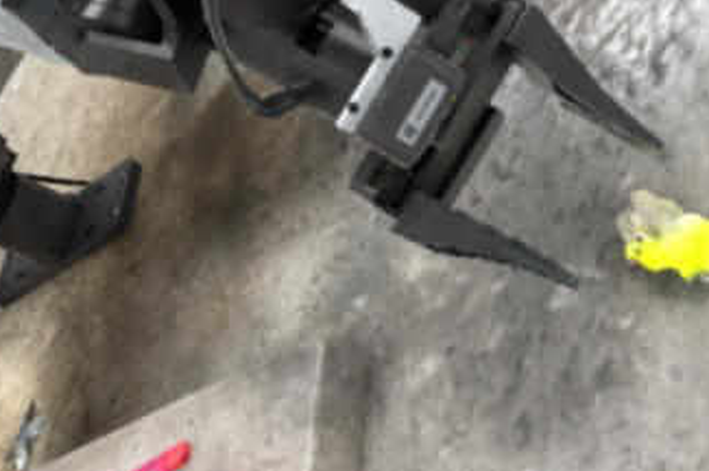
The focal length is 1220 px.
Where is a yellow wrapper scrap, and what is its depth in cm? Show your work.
Position in the image: (655, 249)
Endpoints: (664, 268), (687, 214)
Span in pixels = sqrt((687 - 664)**2 + (268 - 214)**2) = 59 px
Actual span ~ 2.6 cm
Depth = focal length * actual span / span in pixels = 1220 * 2.6 / 59 = 53.8 cm
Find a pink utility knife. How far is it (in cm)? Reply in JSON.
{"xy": [164, 463], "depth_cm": 70.6}
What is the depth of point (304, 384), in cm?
65.4
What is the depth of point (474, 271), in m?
0.661
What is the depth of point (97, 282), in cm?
97.6
